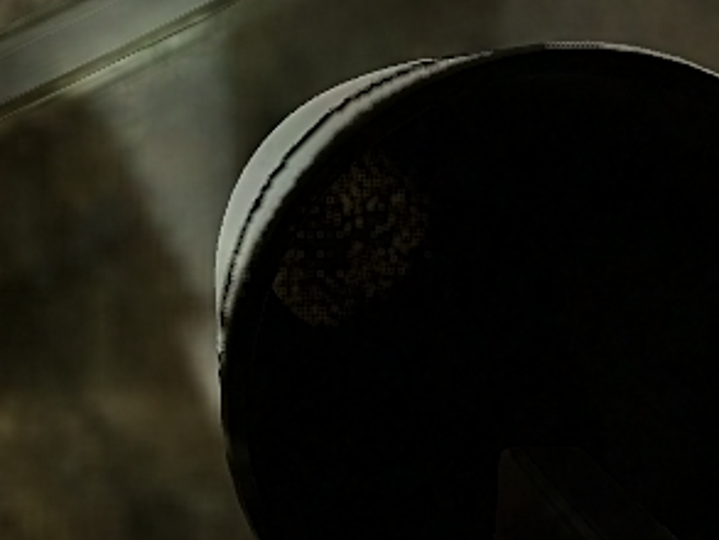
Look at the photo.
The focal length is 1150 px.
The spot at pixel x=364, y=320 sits 30 cm from the camera.
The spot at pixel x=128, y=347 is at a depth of 30 cm.
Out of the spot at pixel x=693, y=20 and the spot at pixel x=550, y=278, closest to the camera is the spot at pixel x=550, y=278.
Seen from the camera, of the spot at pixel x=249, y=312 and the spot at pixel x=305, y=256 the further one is the spot at pixel x=305, y=256.
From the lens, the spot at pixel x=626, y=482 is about 20 cm away.
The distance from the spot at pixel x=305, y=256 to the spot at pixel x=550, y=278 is 7 cm.
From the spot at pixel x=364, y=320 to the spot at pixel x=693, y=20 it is 12 cm.
